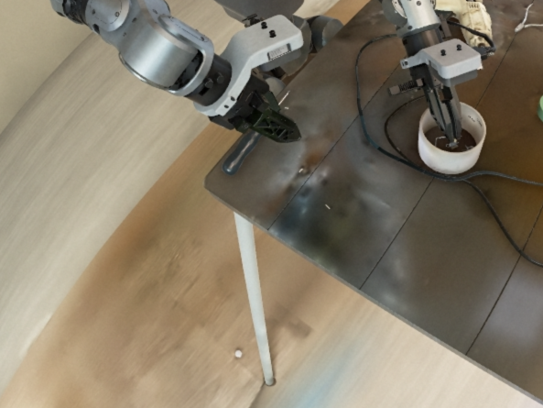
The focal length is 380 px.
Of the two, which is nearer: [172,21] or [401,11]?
[172,21]

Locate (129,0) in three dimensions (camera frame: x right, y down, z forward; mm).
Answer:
(-124, -172, 282)

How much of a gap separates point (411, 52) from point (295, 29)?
6.52 inches

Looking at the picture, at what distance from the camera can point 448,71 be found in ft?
1.105

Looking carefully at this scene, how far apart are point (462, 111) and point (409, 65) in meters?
0.110

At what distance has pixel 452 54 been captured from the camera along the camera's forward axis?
34.3 cm

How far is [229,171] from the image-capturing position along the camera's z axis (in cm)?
55.1

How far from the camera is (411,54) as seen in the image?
0.408 m

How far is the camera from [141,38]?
0.897 feet

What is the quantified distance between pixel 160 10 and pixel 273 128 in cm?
15.8

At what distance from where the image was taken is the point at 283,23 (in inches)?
13.17

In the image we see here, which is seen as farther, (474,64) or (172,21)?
(474,64)

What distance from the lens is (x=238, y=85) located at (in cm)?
33.3

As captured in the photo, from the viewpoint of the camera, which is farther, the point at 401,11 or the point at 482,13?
the point at 482,13

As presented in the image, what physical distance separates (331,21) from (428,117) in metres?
0.466

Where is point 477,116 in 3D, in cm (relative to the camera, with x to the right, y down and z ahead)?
(26.3, -11.3, 43.5)

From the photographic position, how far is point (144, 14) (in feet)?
0.907
